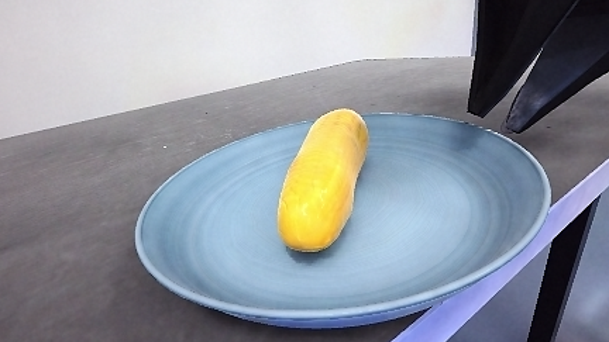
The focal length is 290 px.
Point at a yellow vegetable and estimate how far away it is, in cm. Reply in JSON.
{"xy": [305, 213], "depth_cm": 10.9}
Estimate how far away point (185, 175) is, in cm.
18.4
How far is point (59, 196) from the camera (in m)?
0.249
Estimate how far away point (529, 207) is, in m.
0.111
